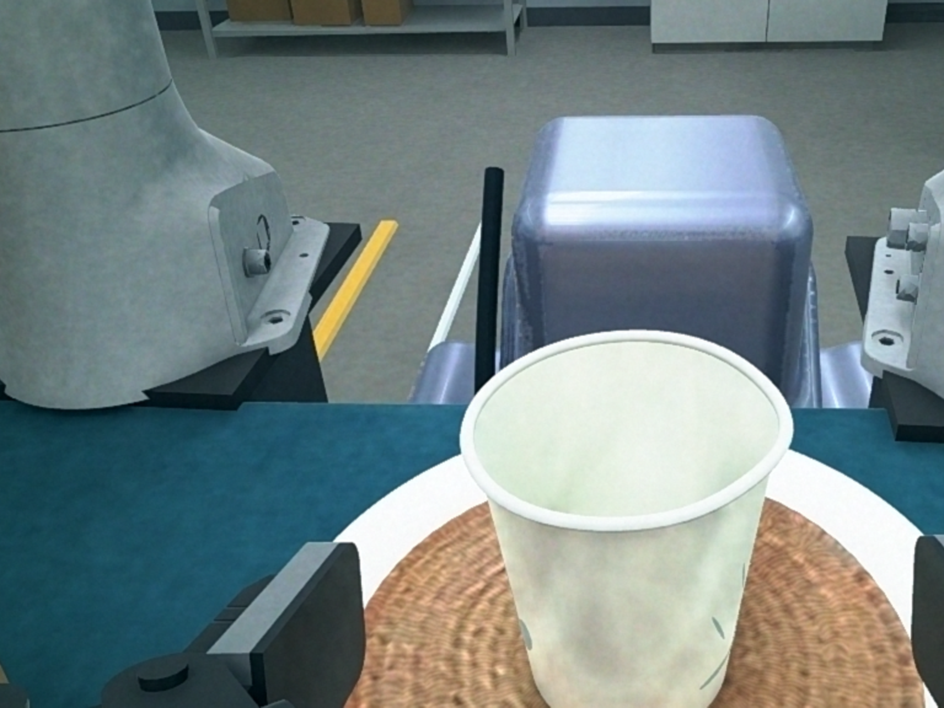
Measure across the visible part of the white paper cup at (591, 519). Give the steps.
True span ≈ 5.9 cm
Edges: (492, 519), (759, 519)
Span in pixels = 759 - 492 = 267 px
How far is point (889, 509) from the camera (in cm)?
29.7
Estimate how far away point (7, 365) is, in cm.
47.3
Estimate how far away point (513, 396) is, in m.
0.229
